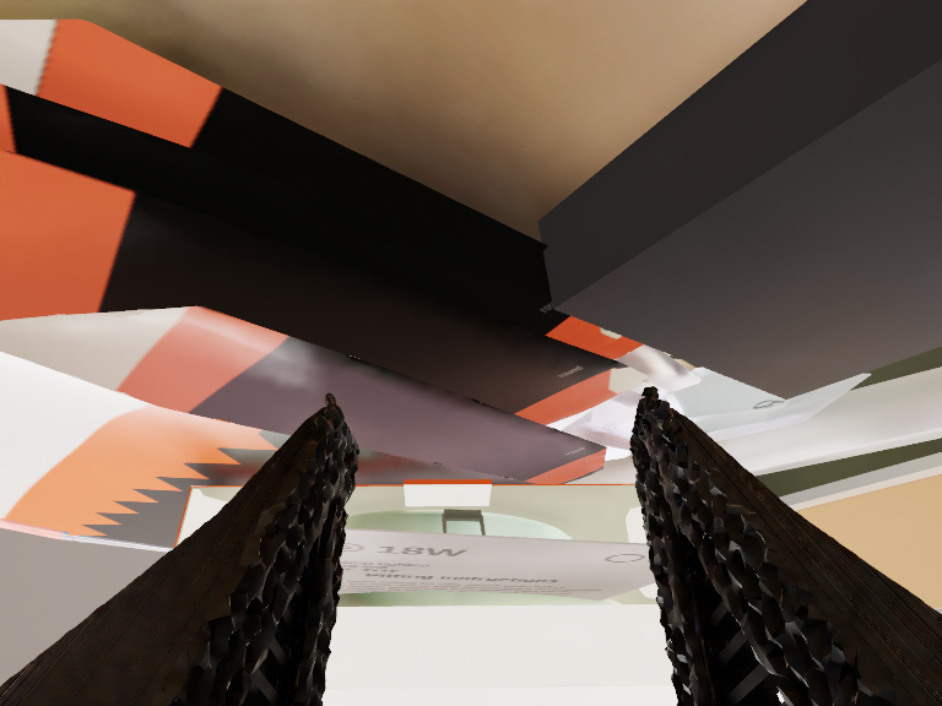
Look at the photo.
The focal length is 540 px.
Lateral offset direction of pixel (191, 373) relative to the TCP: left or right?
Left

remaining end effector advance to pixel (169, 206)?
55 mm

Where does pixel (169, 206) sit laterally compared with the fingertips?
Left by 79 mm

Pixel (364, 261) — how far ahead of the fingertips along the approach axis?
81 mm

